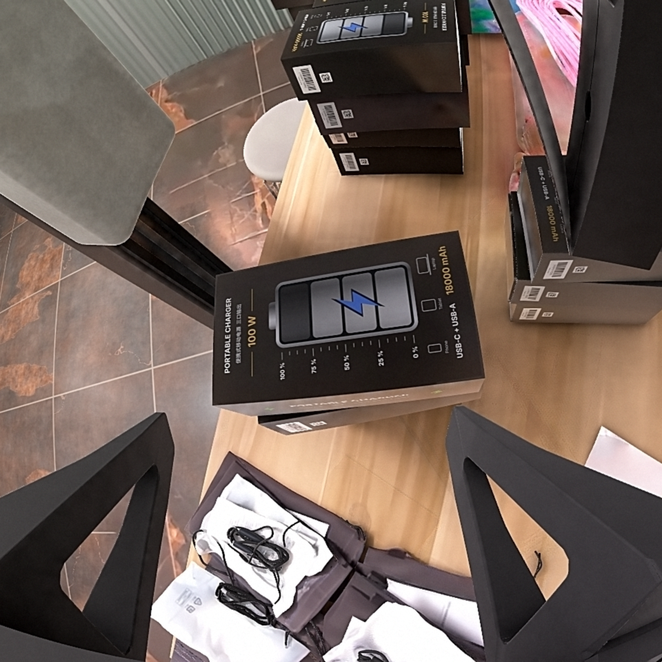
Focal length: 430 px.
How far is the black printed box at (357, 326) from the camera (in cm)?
29.2
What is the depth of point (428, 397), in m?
0.30
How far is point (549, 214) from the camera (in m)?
0.30
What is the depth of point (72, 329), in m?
1.75
